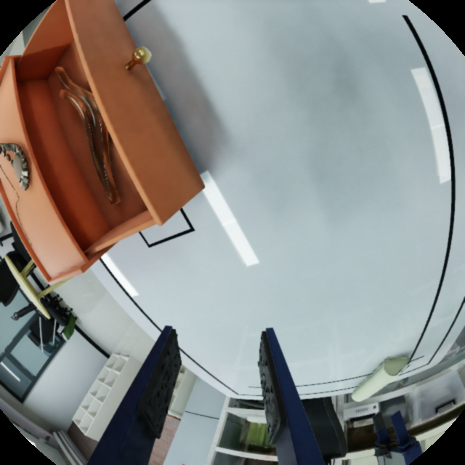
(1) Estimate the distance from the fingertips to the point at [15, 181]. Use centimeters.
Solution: 25.1 centimeters.
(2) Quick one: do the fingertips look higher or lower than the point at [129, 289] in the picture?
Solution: Lower.
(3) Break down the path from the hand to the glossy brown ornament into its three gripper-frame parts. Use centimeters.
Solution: Left: 12.0 centimeters, up: 15.8 centimeters, forward: 5.9 centimeters.
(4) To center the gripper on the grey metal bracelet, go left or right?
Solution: Left.
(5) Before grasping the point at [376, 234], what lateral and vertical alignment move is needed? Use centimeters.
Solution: Right: 13.3 centimeters, up: 4.9 centimeters.
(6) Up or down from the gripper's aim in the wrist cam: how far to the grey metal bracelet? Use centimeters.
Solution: Up: 11.2 centimeters.
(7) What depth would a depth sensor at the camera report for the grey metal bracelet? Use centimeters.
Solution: 9.5 centimeters.
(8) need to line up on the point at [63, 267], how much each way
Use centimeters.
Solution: Left: 16.8 centimeters, up: 1.3 centimeters.
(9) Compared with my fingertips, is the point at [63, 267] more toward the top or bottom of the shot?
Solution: Top.
